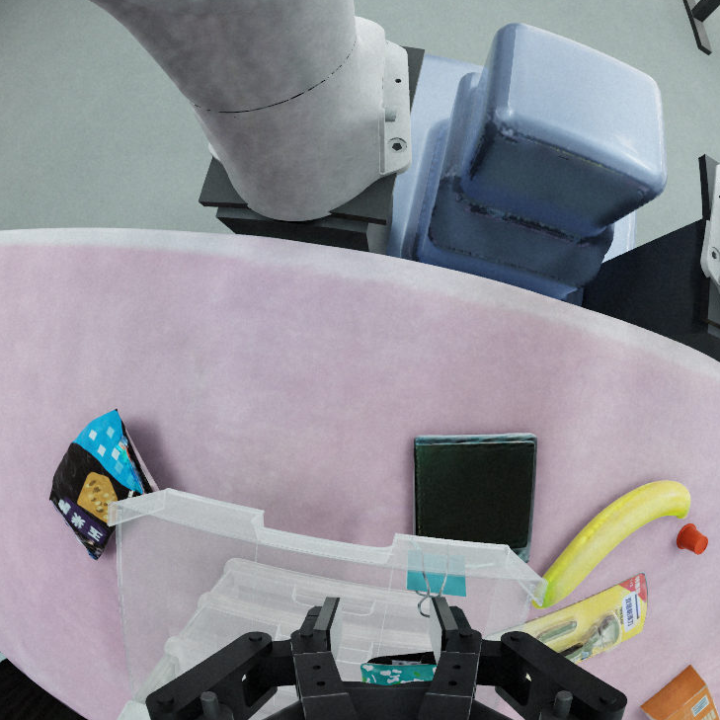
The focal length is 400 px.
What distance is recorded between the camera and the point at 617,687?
294mm

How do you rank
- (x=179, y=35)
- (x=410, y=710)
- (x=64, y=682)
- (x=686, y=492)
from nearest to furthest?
1. (x=410, y=710)
2. (x=179, y=35)
3. (x=686, y=492)
4. (x=64, y=682)

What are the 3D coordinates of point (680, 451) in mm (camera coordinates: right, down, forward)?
(322, 83, 298)

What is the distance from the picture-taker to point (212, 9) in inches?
4.15

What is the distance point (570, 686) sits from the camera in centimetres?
7.3

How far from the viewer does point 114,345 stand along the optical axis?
0.34 m

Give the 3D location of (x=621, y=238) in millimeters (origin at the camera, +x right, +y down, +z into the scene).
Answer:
(496, -250, 627)

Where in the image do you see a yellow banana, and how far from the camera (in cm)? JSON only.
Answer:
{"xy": [568, 563], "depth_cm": 28.2}

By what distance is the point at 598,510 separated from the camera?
0.30 m

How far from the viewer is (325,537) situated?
0.32 m

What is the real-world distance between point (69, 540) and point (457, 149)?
2.211ft

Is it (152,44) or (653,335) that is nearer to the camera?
(152,44)

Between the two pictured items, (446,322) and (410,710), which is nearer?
(410,710)

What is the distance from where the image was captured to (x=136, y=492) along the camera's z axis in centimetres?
29.2

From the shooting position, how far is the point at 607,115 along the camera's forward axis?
0.947 feet

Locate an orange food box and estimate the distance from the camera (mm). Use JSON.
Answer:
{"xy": [696, 718], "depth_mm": 232}

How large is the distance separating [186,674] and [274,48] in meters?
0.24

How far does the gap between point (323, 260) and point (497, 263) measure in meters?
0.31

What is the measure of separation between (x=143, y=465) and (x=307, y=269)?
0.22 metres
